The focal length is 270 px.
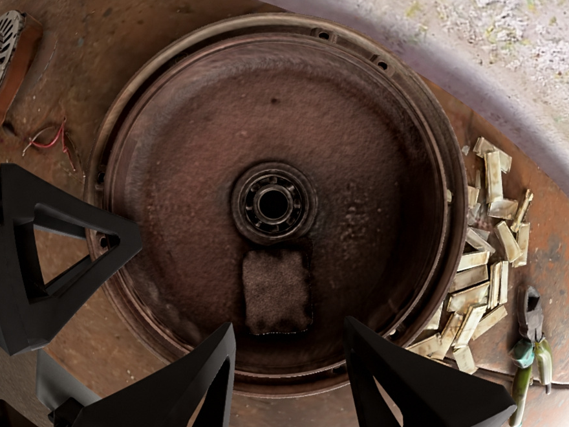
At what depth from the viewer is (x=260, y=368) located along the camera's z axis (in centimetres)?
12.1

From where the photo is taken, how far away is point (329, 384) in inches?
4.85

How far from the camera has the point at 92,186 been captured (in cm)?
12.2

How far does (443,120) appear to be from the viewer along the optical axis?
0.120 metres

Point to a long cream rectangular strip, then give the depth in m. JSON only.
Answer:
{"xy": [495, 171], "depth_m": 0.152}

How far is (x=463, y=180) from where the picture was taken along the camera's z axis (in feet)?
0.393

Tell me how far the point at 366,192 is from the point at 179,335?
123 mm

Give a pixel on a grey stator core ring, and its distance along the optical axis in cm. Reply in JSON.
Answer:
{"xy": [16, 44], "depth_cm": 12.4}

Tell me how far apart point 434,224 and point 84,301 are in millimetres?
162

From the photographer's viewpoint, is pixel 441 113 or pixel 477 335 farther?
pixel 477 335

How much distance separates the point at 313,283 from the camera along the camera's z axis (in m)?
0.143

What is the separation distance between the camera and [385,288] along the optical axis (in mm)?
136

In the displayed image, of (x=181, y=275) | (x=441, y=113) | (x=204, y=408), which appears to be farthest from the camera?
(x=181, y=275)

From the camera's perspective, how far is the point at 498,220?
16.3 centimetres

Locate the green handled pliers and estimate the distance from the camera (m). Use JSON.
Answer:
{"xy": [525, 352], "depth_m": 0.148}

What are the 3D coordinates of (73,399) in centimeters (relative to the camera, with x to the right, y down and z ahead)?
(-54.9, 50.0, 44.5)

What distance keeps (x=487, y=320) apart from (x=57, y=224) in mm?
294

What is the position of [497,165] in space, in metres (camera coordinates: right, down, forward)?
(0.153, -0.032, 0.152)

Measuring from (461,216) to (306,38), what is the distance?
0.121 meters

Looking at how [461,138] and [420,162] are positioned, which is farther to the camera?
[461,138]
